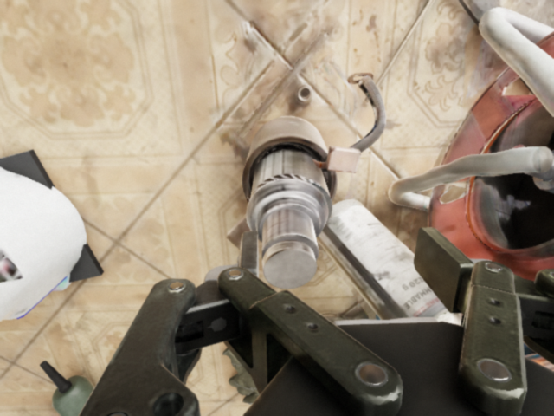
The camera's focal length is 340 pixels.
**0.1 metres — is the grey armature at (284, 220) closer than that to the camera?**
No.

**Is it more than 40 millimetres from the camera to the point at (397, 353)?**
Yes.

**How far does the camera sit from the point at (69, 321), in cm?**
48.6 centimetres.

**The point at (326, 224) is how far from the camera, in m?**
0.374 metres.

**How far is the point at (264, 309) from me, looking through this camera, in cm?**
9.0 centimetres.

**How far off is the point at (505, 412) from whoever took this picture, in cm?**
6.5 centimetres.

